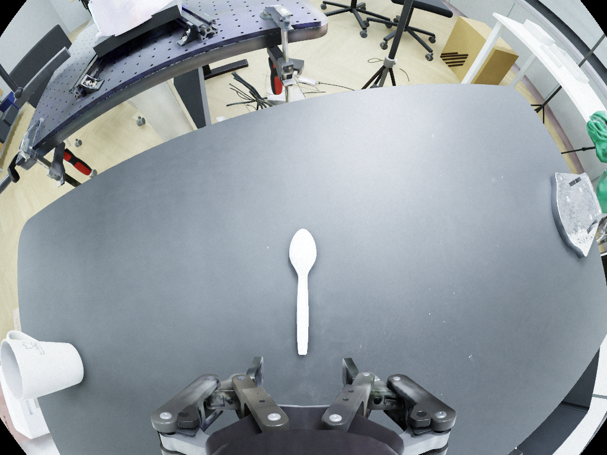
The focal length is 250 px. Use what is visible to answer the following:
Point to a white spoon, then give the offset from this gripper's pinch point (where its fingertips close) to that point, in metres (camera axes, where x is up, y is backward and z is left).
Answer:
[303,244], offset (0.093, -0.100, 0.000)

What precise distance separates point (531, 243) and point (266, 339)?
43.6 cm

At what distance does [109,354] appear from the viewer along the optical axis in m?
0.24

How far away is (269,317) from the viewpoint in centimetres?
26.4

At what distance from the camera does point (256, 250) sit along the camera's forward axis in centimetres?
28.7

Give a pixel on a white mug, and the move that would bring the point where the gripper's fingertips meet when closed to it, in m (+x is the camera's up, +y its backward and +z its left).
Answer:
(63, 369), offset (-0.088, -0.010, 0.338)

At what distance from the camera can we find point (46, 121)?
0.26m

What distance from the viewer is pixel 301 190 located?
30.9 centimetres

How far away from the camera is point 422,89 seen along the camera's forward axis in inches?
14.65

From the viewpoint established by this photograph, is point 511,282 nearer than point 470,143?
Yes

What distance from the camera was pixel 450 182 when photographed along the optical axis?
1.035 ft

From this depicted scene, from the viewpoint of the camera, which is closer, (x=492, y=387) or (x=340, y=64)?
(x=492, y=387)

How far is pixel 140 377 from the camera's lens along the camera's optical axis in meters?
0.23

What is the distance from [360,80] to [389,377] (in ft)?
5.39

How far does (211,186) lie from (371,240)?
0.714 ft

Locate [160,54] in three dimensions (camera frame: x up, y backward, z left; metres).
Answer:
(0.281, -0.283, 0.232)

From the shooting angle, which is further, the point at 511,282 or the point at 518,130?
the point at 518,130

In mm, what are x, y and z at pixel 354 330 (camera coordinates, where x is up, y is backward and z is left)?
(-118, -260, -58)

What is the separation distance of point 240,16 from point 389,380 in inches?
20.47
